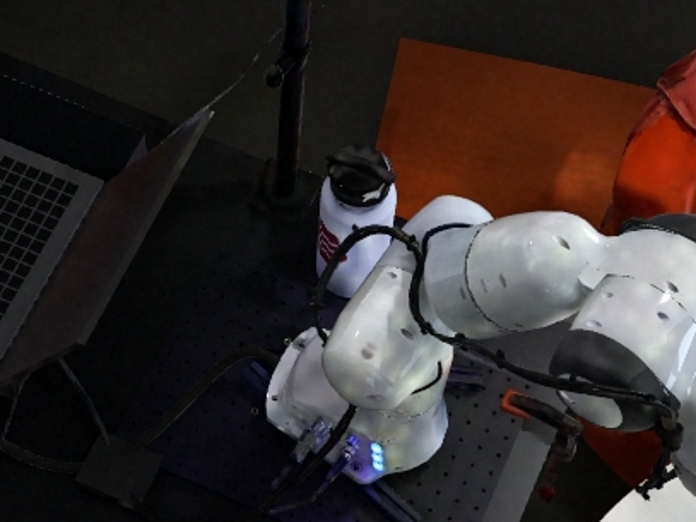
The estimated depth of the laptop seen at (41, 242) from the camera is 2.05 metres.
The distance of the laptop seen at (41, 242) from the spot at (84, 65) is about 1.29 metres.
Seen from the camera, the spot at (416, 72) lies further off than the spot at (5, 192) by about 1.24 metres.
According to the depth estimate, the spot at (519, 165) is 3.23 metres from the camera.
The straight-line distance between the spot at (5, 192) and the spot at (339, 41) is 1.38 metres.
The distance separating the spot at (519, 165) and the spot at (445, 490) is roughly 1.31 metres.
